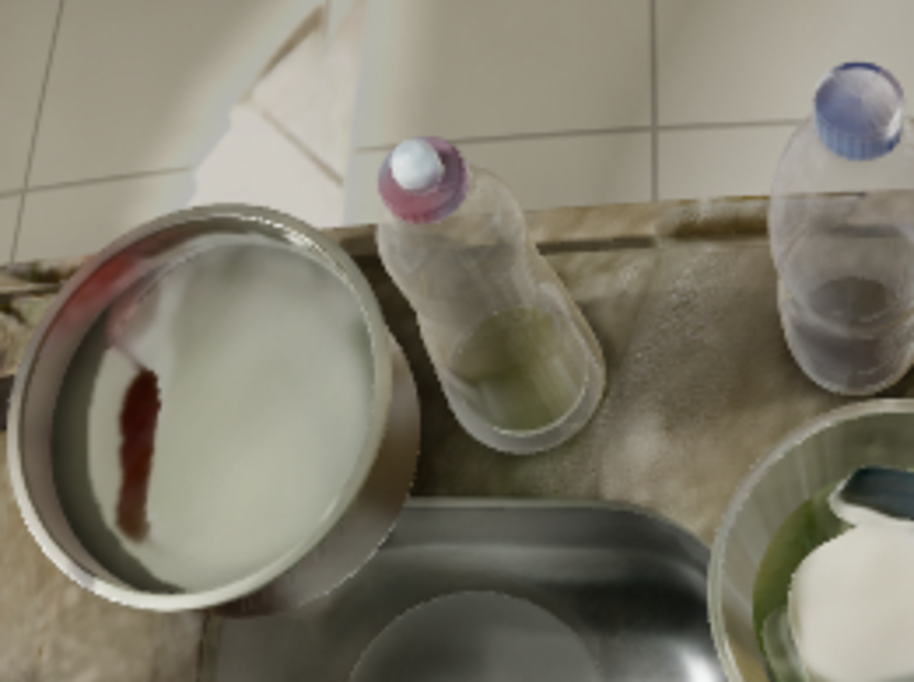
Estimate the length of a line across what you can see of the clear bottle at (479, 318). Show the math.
Physical size ≈ 5.9 cm
Edges: (427, 345), (560, 279)
Apparent size = √((560 − 427)² + (345 − 279)²) = 148 px
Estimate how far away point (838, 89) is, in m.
0.386
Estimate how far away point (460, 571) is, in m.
0.717
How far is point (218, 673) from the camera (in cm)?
64.9
